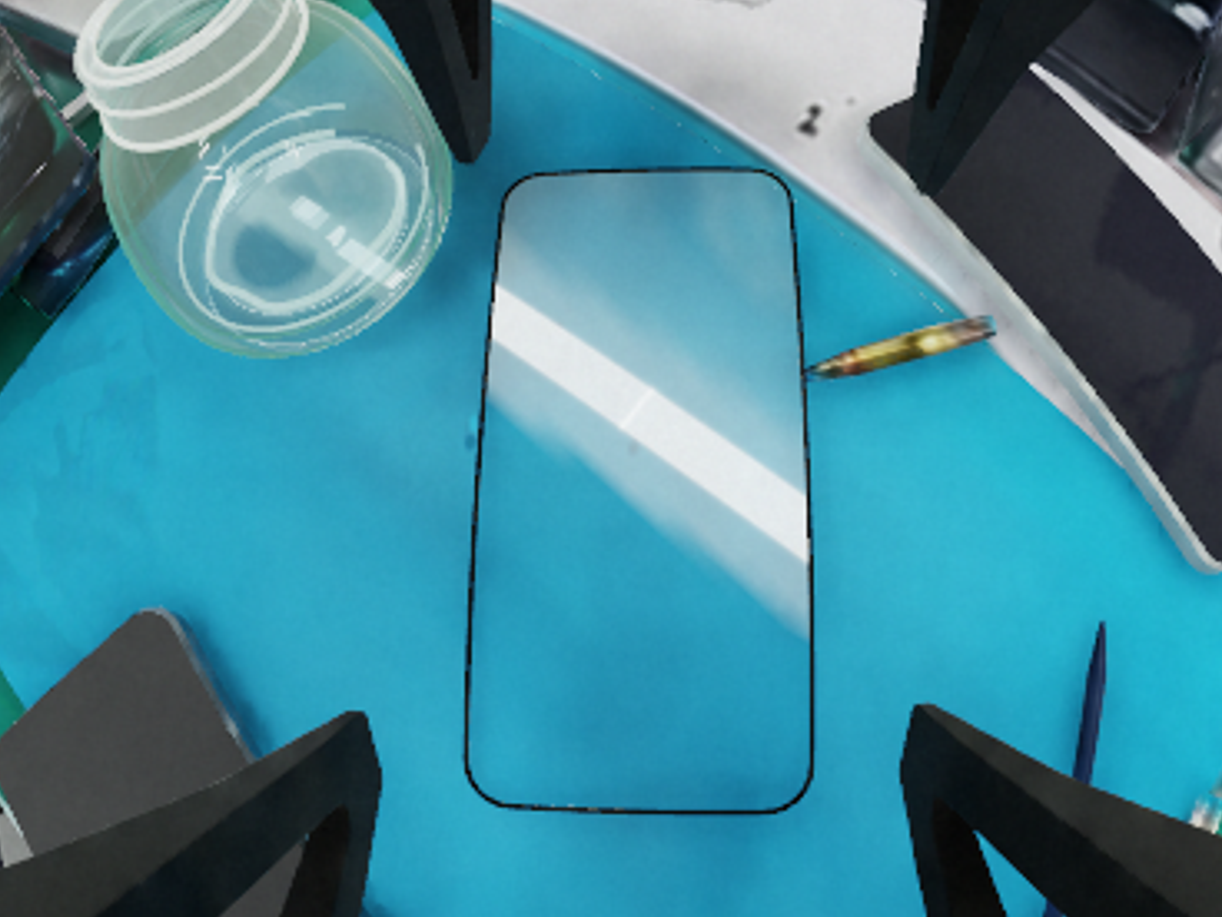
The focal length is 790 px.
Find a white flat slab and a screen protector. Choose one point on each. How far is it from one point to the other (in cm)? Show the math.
White flat slab: pixel (768, 84), depth ≈ 19.5 cm
Screen protector: pixel (645, 699), depth ≈ 15.5 cm
Gap across the image ≈ 16.0 cm
Depth gap = 19.5 - 15.5 = 4.0 cm
Distance = √(gap across the image² + depth gap²) = √(16.0² + 4.0²) = 16.5 cm
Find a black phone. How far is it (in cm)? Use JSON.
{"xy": [1147, 353], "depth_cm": 16.9}
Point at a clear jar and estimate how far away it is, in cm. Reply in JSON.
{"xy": [290, 184], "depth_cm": 12.6}
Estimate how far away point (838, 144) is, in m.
0.191
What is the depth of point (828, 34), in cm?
20.0
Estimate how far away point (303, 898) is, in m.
0.091
